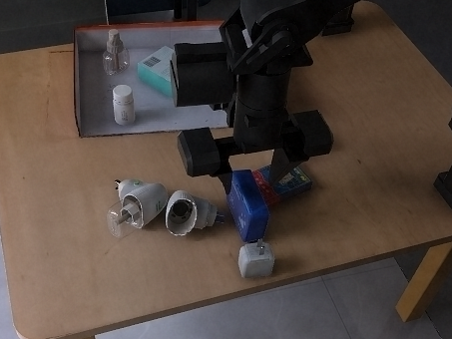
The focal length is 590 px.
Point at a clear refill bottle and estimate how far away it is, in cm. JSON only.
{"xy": [115, 62], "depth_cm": 99.6}
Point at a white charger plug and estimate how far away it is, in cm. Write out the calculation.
Position in the image: (258, 259)
Endpoints: (238, 261), (274, 256)
Size in the image = √((274 − 238)² + (261 − 256)²) = 36 px
Real size ≈ 4.8 cm
Distance = focal length × real size ÷ size in the image = 590 × 4.8 ÷ 36 = 78.7 cm
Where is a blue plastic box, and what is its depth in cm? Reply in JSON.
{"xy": [248, 226], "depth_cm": 78.3}
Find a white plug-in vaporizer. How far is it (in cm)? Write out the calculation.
Position in the image: (185, 203)
Endpoints: (187, 233), (201, 198)
Size in the image = √((201 − 187)² + (233 − 198)²) = 38 px
Real size ≈ 5.2 cm
Distance = focal length × real size ÷ size in the image = 590 × 5.2 ÷ 38 = 80.7 cm
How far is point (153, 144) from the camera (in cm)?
92.8
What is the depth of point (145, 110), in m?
0.973
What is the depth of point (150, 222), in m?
0.832
